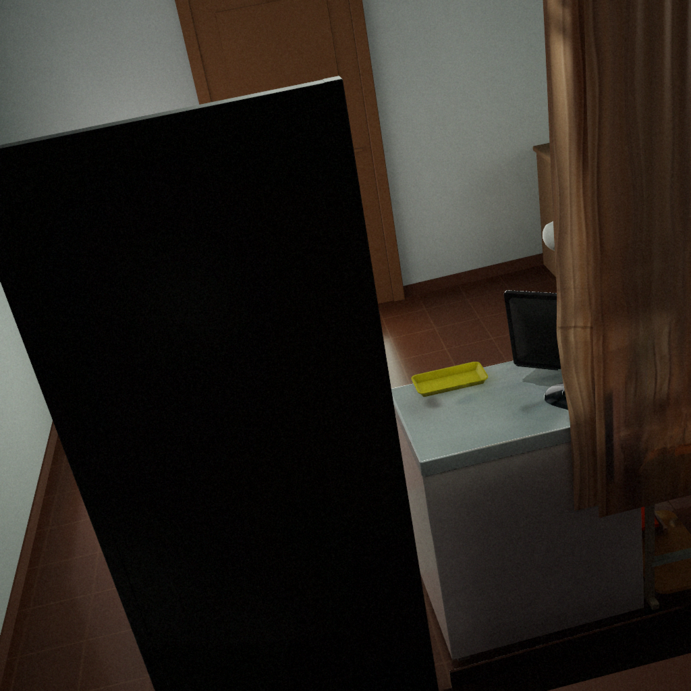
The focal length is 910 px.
From the viewpoint of this photo, the yellow tray at pixel (432, 380) is 318 cm away.
The depth of the spot at pixel (570, 318) is 266 cm.
Depth comparison of the spot at pixel (573, 38) and the spot at pixel (593, 479): the farther is the spot at pixel (593, 479).
The image puts the spot at pixel (563, 422) at a depth of 283 cm.
The z-distance from the camera to the spot at pixel (419, 450) is 282 cm.
Relative to the camera, the spot at pixel (431, 470) sits at a depth of 278 cm.
The vector from the yellow tray at pixel (432, 380) to the spot at pixel (570, 318) has a length of 66 cm.
